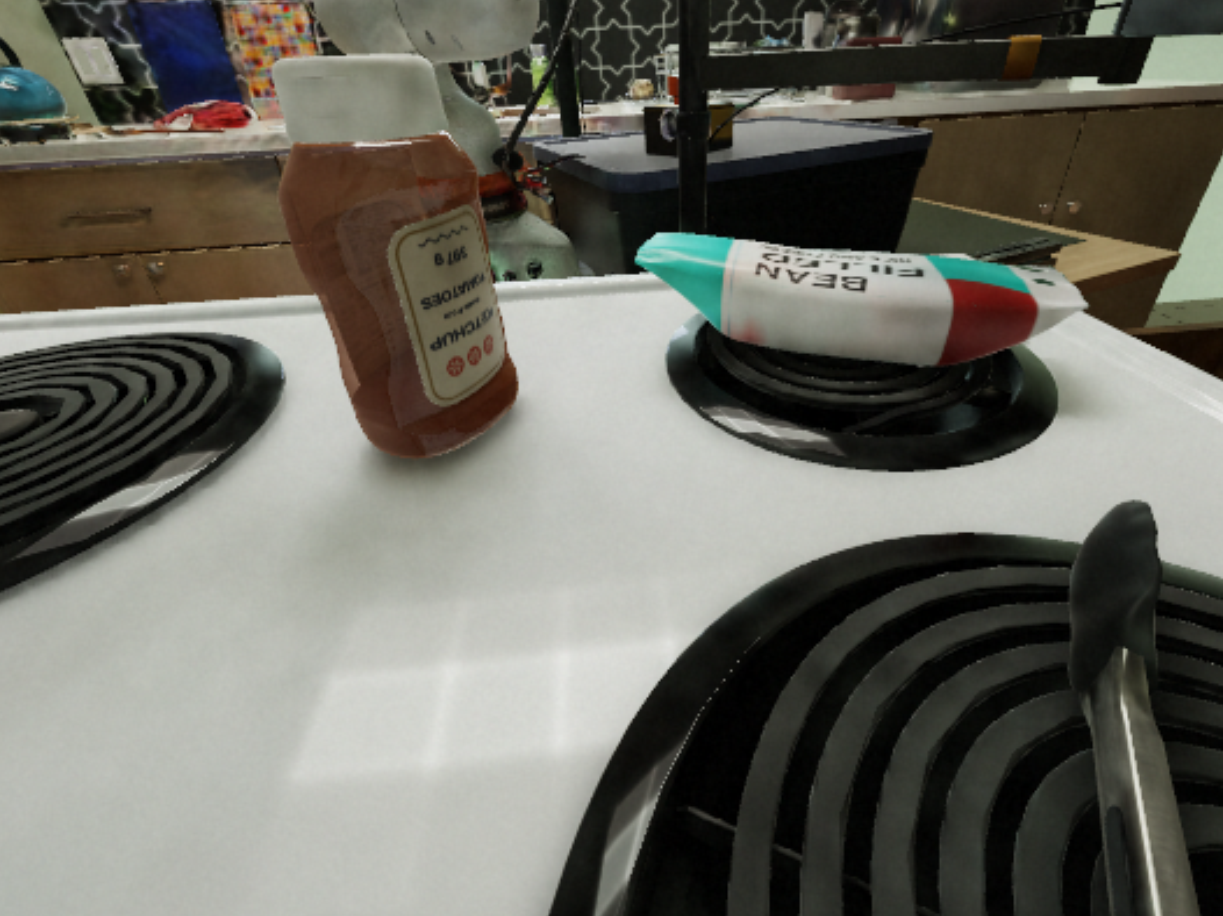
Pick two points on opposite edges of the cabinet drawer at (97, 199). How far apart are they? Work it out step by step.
Actual span: about 21.0 cm
Edges: (96, 165), (101, 253)
Span in the image = sqrt((101 - 96)^2 + (253 - 165)^2) = 88 px
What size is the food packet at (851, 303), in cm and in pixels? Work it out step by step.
Actual span: about 17.2 cm
Edges: (672, 288), (1062, 322)
Span in the image = sqrt((1062 - 672)^2 + (322 - 288)^2) = 391 px
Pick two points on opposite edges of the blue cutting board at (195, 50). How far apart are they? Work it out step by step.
Actual span: about 23.4 cm
Edges: (149, 66), (222, 42)
Span in the image = sqrt((222 - 149)^2 + (66 - 42)^2) = 77 px
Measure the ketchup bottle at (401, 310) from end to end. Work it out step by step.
Actual span: about 11.9 cm
Edges: (369, 141), (430, 455)
Span in the image = sqrt((430 - 369)^2 + (455 - 141)^2) = 320 px
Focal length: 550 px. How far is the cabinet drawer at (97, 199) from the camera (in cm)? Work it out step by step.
Distance = focal length * actual span / span in the image = 550 * 21.0 / 88 = 131.2 cm
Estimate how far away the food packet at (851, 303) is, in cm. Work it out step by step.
Distance = focal length * actual span / span in the image = 550 * 17.2 / 391 = 24.2 cm
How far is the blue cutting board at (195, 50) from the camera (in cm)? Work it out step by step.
Distance = focal length * actual span / span in the image = 550 * 23.4 / 77 = 167.1 cm
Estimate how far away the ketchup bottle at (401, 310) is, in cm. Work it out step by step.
Distance = focal length * actual span / span in the image = 550 * 11.9 / 320 = 20.5 cm
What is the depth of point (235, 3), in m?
1.630
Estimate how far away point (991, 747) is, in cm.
11.8
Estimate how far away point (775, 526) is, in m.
0.193
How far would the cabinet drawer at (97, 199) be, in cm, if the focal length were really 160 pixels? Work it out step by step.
Distance = focal length * actual span / span in the image = 160 * 21.0 / 88 = 38.2 cm
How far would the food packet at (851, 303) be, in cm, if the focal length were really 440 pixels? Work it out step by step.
Distance = focal length * actual span / span in the image = 440 * 17.2 / 391 = 19.4 cm
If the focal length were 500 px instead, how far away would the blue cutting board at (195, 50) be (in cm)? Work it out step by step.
Distance = focal length * actual span / span in the image = 500 * 23.4 / 77 = 151.9 cm
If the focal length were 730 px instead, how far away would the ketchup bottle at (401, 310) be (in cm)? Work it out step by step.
Distance = focal length * actual span / span in the image = 730 * 11.9 / 320 = 27.1 cm
